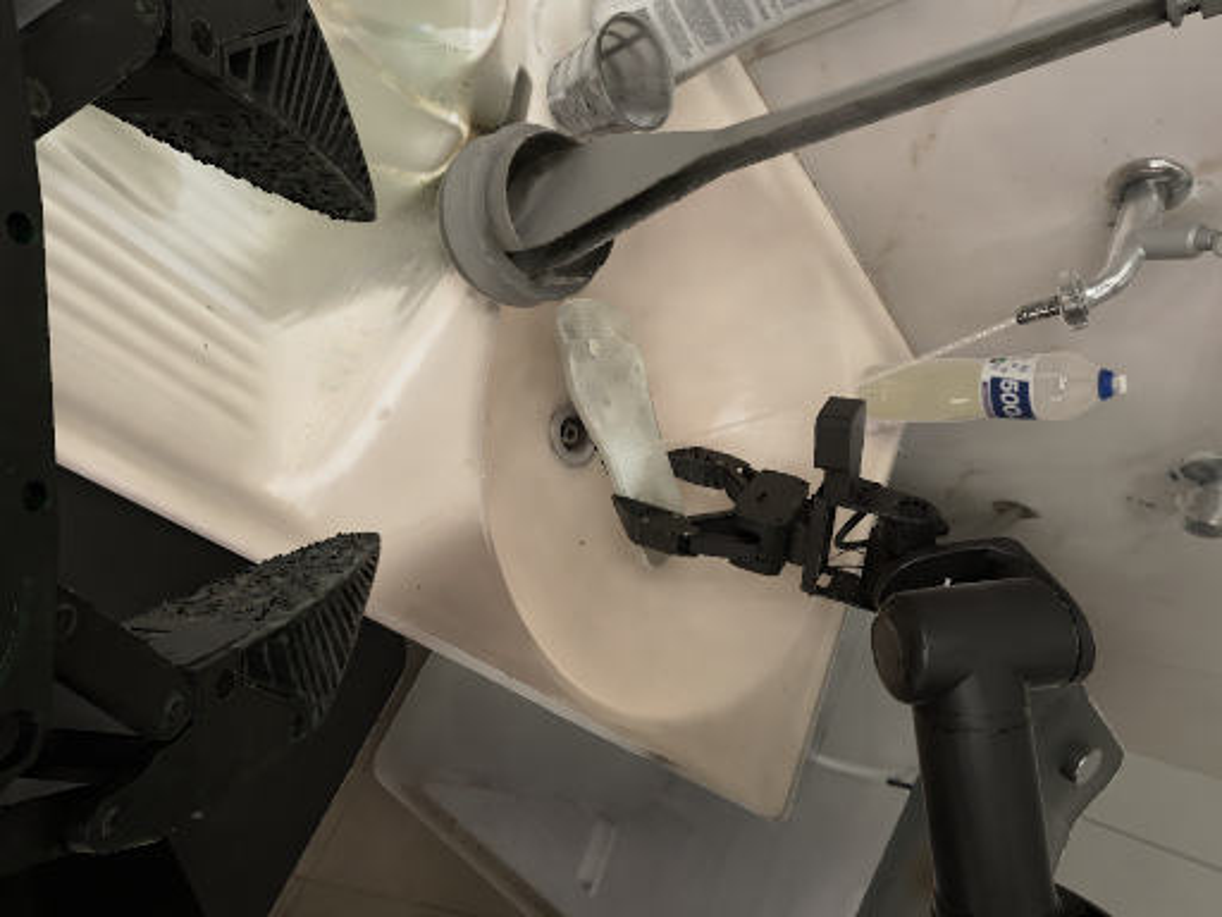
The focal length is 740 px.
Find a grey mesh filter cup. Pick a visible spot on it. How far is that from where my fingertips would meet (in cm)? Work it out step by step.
Where the fingertips would meet: pixel (382, 380), depth ~ 20.1 cm
Grey mesh filter cup: pixel (621, 87), depth ~ 48.6 cm
Forward = object depth - fingertip depth = 48.6 - 20.1 = 28.5 cm
Right of the fingertips ~ 6.9 cm
Down from the fingertips ~ -22.2 cm
Total distance = sqrt(forward**2 + right**2 + down**2) = sqrt(28.5**2 + 6.9**2 + (-22.2)**2) = 36.8 cm
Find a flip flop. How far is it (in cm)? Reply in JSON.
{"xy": [590, 376], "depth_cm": 62.8}
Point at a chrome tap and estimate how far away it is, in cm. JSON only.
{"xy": [1142, 197], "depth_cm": 49.8}
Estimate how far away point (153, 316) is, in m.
0.354
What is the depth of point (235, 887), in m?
0.926
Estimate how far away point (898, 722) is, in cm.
81.4
